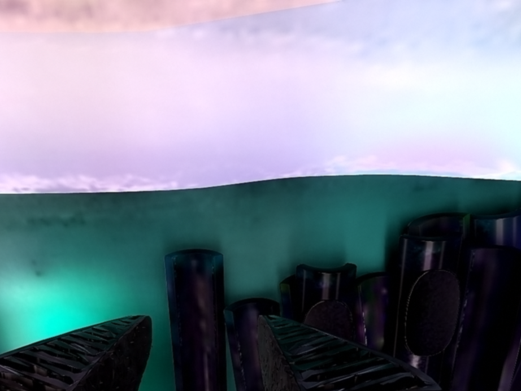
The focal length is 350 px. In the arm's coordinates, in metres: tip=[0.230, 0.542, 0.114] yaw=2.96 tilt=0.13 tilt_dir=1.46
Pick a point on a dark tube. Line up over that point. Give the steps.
Dark tube: pixel (420, 340)
Spot straight below the gripper: (208, 286)
Error right in the image ≈ 0.080 m
Error up in the image ≈ -0.017 m
Image right, in the arm's axes = (cos(yaw), sin(yaw)) = (cos(2.96), sin(2.96)) = (-0.984, 0.181)
Image up, in the arm's axes = (-sin(yaw), cos(yaw)) = (-0.181, -0.984)
Move = error right × image right + error up × image up = 0.080 × (-0.984, 0.181) + (-0.017) × (-0.181, -0.984) = (-0.076, 0.031) m
New position = tip + move = (0.230, 0.542) + (-0.076, 0.031) = (0.154, 0.573) m
Length of the move = √((-0.076)² + 0.031²) = 0.082 m
Lined up already (within 0.02 m)? 0.082 ≥ 0.02, so no
